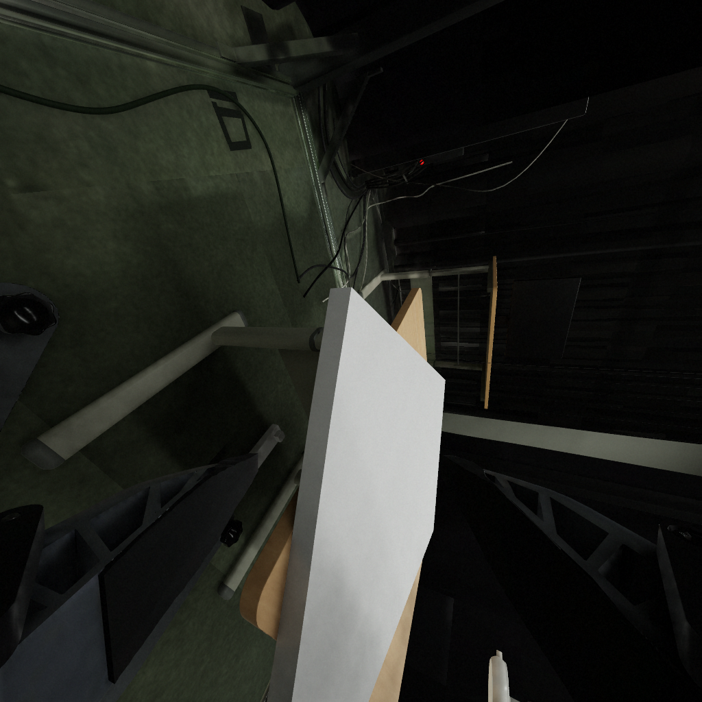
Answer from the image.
(1) what is distance of the white desk lamp at (x=498, y=665) to the camera
Answer in cm.
Solution: 56.3 cm
(2) Is the separation between the white board at (x=361, y=388) and the camera under 20 cm?
Solution: no
(3) Depth-wise, which is further back, the point at (x=334, y=420) or the point at (x=521, y=567)?
Solution: the point at (x=334, y=420)
(4) Find the distance between the point at (x=223, y=338) and the camera. Answer in cm.
Solution: 71.0 cm
(5) I need to know which of the point at (x=639, y=572) and the point at (x=494, y=494) is farther from the camera.
Solution: the point at (x=494, y=494)
(6) The white board at (x=361, y=388) from the point at (x=334, y=420), distance? Answer in cm.
Solution: 5.9 cm
